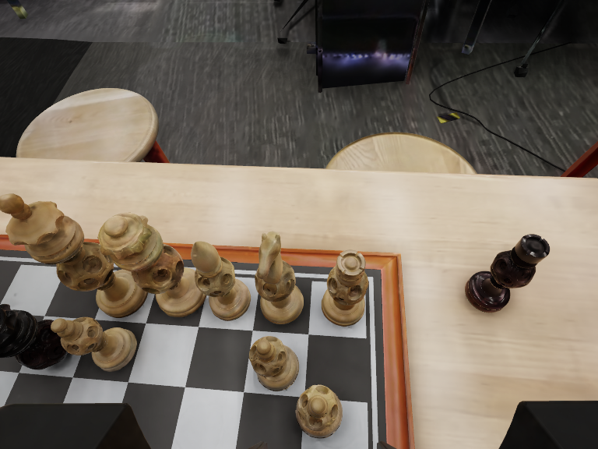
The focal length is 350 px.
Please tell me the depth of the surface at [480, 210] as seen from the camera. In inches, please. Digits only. 12.3
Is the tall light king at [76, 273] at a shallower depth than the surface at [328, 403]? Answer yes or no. no
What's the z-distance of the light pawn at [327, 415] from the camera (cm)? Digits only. 17.3
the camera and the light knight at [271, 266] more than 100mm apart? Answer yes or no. yes
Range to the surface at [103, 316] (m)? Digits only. 0.260
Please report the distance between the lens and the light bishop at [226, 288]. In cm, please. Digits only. 21.4
